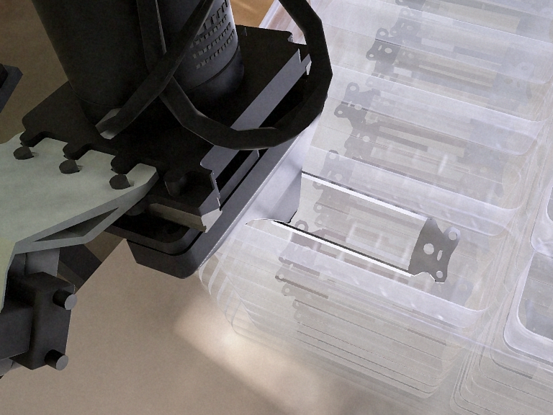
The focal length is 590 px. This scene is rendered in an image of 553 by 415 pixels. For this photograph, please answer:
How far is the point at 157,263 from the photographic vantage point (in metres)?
0.184

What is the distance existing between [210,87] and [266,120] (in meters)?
0.039

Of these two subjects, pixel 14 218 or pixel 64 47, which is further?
pixel 64 47

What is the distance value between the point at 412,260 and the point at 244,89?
0.414 feet

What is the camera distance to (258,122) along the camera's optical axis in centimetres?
19.4

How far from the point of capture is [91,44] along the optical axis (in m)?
0.163

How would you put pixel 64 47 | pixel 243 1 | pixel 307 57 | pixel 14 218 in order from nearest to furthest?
pixel 14 218 → pixel 64 47 → pixel 307 57 → pixel 243 1

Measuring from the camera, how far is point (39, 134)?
0.635 ft

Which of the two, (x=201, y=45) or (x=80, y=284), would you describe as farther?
(x=80, y=284)

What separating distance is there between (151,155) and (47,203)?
0.109 ft

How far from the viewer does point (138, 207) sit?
0.559 feet

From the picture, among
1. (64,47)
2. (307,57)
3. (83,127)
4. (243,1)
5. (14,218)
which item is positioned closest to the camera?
(14,218)

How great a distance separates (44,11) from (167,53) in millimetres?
42

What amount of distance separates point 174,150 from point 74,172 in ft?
0.100

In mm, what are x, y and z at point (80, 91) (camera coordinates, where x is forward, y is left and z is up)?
(182, 60, 36)

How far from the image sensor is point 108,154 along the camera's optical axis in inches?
7.22

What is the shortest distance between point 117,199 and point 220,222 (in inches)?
1.50

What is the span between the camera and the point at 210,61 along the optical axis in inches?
7.01

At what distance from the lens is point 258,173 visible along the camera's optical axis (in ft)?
0.666

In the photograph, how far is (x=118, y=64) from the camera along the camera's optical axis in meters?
0.167

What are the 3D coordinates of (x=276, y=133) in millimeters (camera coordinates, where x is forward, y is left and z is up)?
(160, 0, 20)

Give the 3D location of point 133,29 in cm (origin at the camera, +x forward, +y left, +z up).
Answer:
(16.0, 3.9, 4.8)
